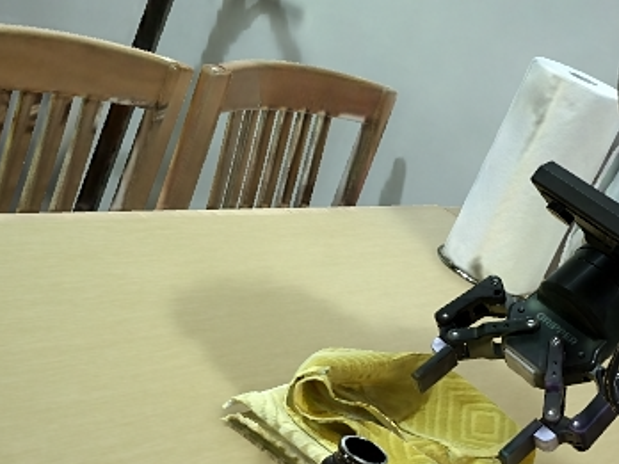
What's the extra depth of point (x=514, y=203) beyond point (x=618, y=285) in meters? Answer in JSON. -> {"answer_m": 0.65}
what is distance of the chair at pixel (x=2, y=63) to the camera
Use meters. Answer in JSON. -> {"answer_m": 1.37}
Find the real distance, not the image one, between point (x=262, y=324) and the chair at pixel (x=2, y=63). Use meters. Answer in JSON. -> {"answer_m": 0.44}
Range to point (x=107, y=232) in meters? Answer in JSON. -> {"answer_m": 1.24}
